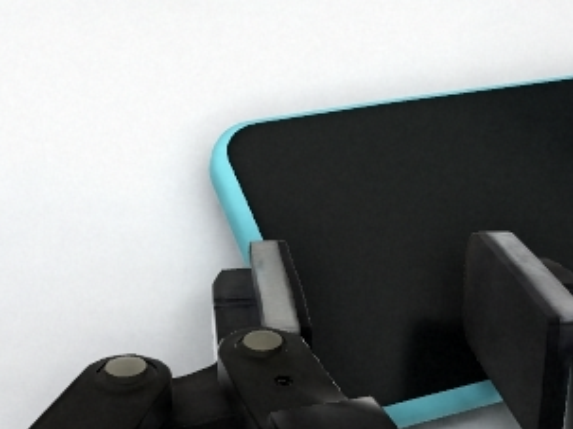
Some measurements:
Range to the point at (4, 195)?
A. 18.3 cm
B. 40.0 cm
A
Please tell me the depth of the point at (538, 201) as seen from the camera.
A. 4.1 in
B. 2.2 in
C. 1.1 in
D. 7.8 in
D
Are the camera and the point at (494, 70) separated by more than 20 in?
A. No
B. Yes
A
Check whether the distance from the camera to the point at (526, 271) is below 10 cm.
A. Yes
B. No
B
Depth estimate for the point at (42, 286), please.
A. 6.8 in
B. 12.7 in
A
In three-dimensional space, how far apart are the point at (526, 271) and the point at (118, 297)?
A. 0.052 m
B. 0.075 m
B
